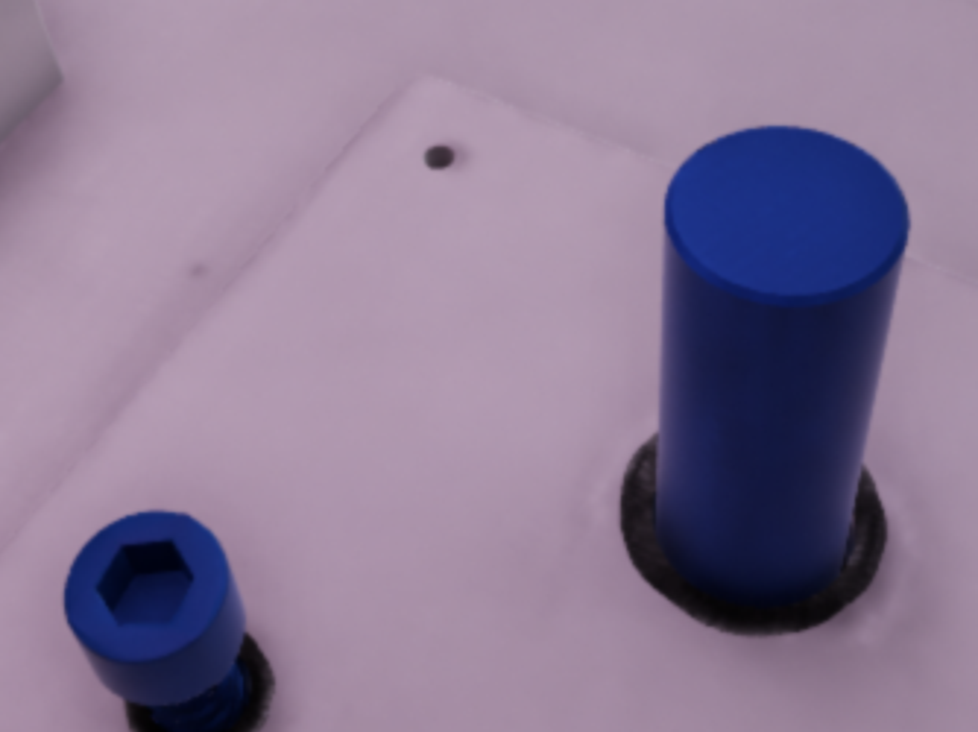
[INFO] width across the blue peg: 0.6 inches
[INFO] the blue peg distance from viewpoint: 4.7 inches
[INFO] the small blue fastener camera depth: 5.0 inches
